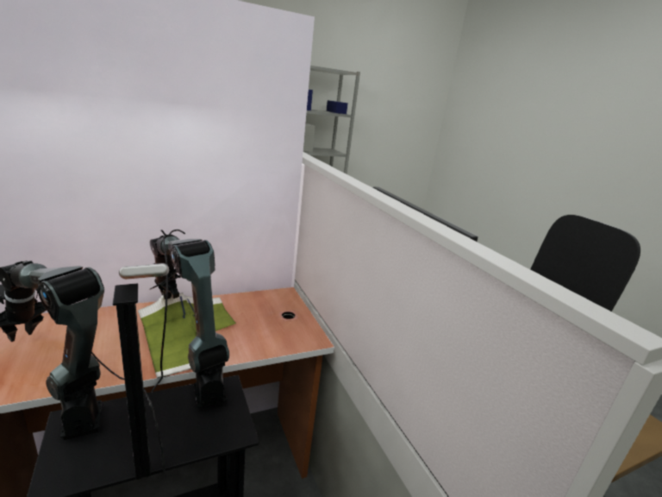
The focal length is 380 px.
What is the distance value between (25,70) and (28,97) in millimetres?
75

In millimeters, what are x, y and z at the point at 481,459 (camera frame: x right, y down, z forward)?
(301, 422, 758)

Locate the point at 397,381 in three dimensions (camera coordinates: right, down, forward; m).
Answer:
(0.179, 0.358, 1.016)

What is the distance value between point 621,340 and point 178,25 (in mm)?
1375

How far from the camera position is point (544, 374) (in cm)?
62.1

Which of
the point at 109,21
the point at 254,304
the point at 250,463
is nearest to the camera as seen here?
the point at 109,21

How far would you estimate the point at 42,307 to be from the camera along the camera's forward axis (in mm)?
1017

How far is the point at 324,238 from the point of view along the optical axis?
1.41 meters

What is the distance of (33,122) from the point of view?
44.65 inches

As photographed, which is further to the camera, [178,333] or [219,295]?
[219,295]

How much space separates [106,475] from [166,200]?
869mm

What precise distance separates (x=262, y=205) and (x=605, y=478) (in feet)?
4.24

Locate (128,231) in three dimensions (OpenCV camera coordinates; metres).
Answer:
(-0.729, -0.061, 1.363)

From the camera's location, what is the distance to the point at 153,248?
1.16 m

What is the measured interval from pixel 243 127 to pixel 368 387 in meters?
1.00

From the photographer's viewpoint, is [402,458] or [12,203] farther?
[12,203]

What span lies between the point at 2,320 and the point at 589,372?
4.147ft

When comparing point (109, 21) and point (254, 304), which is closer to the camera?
point (109, 21)

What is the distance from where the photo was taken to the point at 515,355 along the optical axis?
0.67 m

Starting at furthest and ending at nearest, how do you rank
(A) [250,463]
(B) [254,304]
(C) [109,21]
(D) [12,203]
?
(A) [250,463] → (B) [254,304] → (D) [12,203] → (C) [109,21]

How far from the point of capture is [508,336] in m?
0.68

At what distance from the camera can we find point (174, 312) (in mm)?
1335

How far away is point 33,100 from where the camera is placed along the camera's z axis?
3.657 feet
